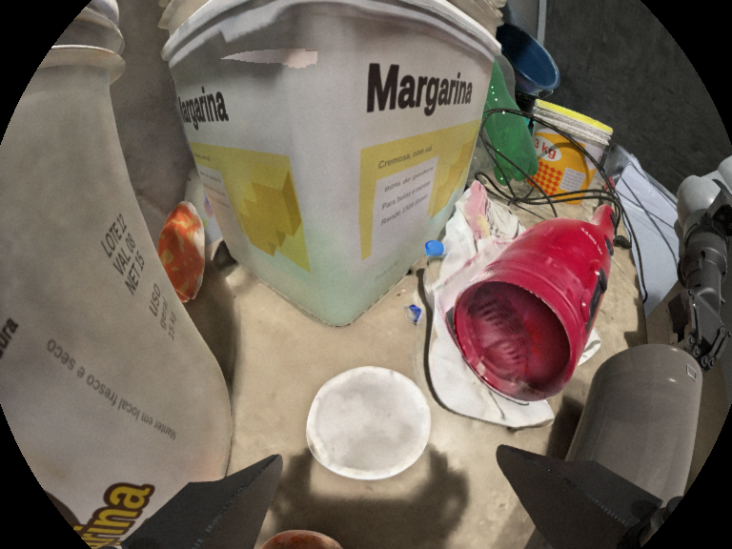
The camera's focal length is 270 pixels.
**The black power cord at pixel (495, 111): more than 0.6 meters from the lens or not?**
no

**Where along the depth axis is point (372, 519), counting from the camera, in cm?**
12.2

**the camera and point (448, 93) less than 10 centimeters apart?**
no

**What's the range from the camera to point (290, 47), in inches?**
3.2

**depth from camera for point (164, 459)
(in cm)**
8.0

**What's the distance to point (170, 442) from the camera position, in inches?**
3.4

